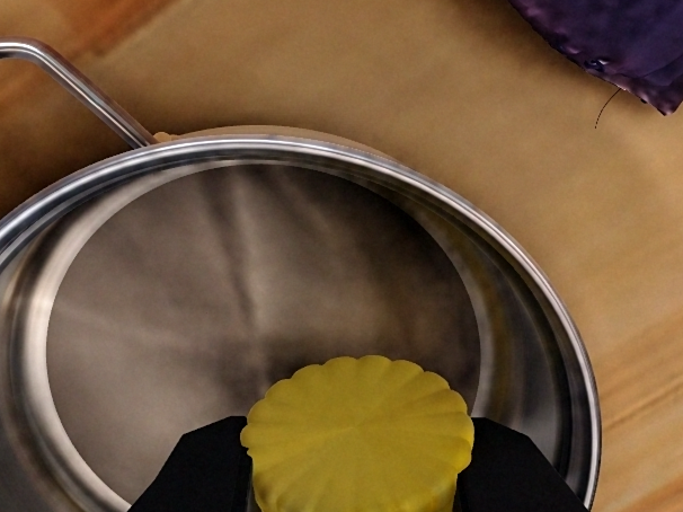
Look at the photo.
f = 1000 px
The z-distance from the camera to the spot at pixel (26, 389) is 16.8 cm.
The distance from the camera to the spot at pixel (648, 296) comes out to 16.7 cm.
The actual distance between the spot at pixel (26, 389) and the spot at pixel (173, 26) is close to 6.6 cm.
